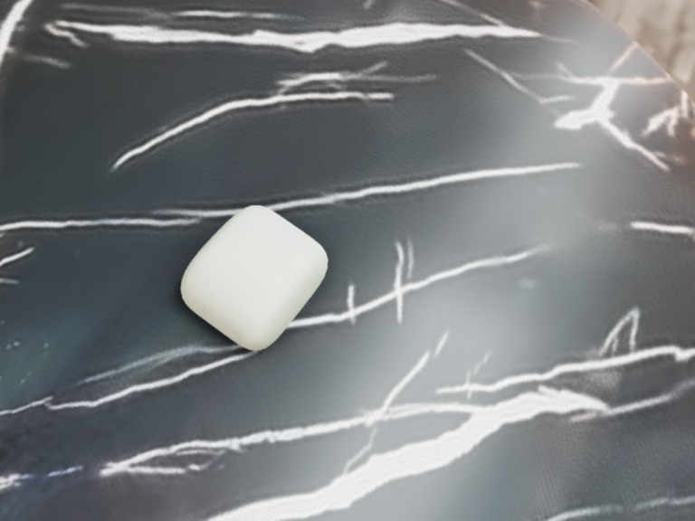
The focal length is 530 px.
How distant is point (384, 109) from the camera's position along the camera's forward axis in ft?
1.312

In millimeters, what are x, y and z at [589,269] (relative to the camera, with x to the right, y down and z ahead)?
(171, 7, 371)

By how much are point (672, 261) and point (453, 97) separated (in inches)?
8.10

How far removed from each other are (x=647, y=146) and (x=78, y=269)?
1.433 feet

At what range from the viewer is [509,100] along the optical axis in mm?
428

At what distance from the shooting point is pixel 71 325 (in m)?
0.292

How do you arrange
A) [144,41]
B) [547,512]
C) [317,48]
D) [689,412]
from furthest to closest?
[317,48], [144,41], [689,412], [547,512]

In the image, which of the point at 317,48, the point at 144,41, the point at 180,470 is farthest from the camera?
the point at 317,48

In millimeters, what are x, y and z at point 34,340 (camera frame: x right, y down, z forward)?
(-170, 43, 285)

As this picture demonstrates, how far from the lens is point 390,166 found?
1.240ft

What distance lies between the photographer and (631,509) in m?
0.305

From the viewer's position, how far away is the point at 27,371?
278mm

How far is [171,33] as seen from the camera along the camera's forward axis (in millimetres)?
393

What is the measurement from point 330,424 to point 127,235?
16.6cm

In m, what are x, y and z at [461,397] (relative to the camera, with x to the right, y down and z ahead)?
(0.068, 0.082, 0.315)

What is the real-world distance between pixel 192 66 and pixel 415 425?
294 millimetres

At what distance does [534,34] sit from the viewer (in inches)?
18.46

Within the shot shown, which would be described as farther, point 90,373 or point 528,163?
point 528,163

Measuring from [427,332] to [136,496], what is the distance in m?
0.184

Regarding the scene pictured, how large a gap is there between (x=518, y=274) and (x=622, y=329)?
0.256 feet

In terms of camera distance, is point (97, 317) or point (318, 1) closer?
point (97, 317)

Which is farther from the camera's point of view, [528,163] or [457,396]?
[528,163]

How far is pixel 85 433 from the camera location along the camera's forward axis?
0.887ft
